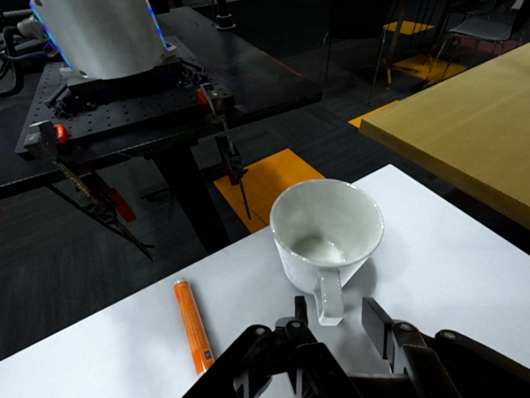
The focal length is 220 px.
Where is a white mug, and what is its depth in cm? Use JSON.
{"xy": [335, 231], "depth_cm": 25.3}
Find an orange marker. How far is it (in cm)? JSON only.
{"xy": [205, 353], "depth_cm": 19.3}
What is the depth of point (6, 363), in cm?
21.0
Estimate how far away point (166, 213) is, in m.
1.295
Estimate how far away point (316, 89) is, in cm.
38.2
